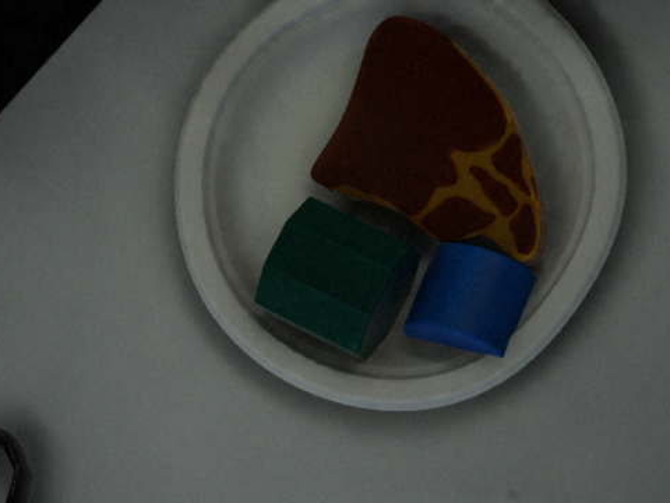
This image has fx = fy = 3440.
[INFO] camera-to-green faceted block at (307, 280) distance: 111.1 centimeters
[INFO] the surface at (18, 206) depth: 117.7 centimeters
[INFO] sensor-to-blue half round block at (476, 288) distance: 111.7 centimeters
[INFO] the blue half round block at (476, 288) / the toy steak at (387, 143) distance: 6.1 centimeters
